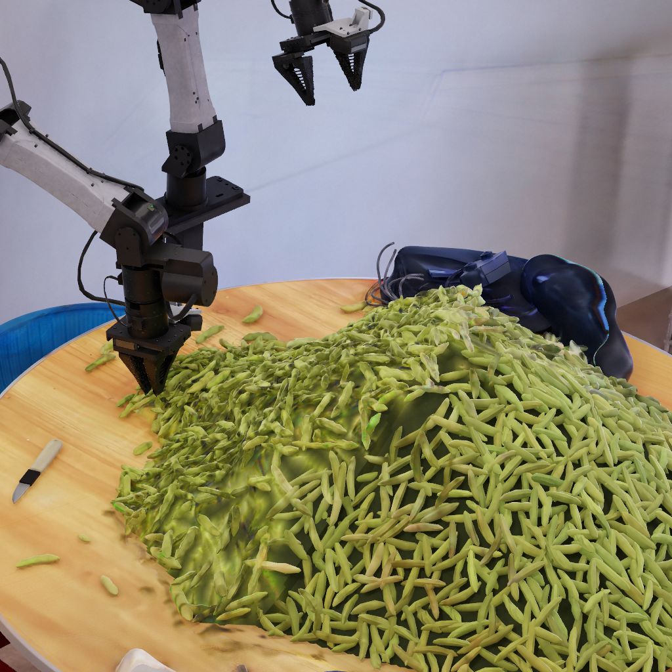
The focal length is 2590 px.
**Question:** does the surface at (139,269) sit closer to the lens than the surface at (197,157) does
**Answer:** yes

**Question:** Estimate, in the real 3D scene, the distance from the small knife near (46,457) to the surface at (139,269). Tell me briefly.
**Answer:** It's about 29 cm.

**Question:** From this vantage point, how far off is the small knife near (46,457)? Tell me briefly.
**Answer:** 351 cm from the camera.

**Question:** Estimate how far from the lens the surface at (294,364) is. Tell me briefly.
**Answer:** It's roughly 342 cm from the lens.

